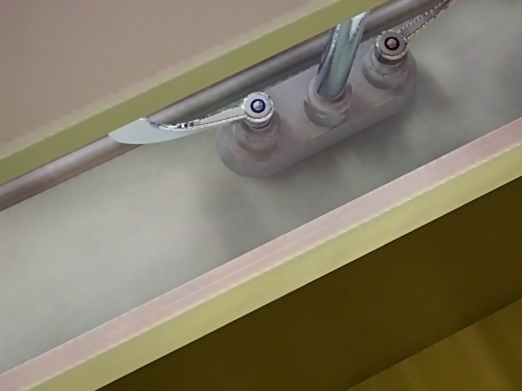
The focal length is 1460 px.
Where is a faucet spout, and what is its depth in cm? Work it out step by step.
Position in the image: (345, 33)
Endpoints: (324, 46), (354, 56)
Size in the image = sqrt((354 - 324)**2 + (56 - 46)**2) = 32 px
True size ~ 2.0 cm
Distance from the camera = focal length * true size / size in the image = 1460 * 2.0 / 32 = 91.2 cm
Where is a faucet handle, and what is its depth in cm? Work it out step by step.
Position in the image: (141, 130)
Endpoints: (114, 140), (273, 106)
Size in the image = sqrt((273 - 114)**2 + (140 - 106)**2) = 163 px
True size ~ 10.8 cm
Distance from the camera = focal length * true size / size in the image = 1460 * 10.8 / 163 = 96.7 cm
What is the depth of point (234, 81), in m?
1.026
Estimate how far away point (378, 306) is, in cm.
127.6
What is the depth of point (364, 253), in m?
0.997
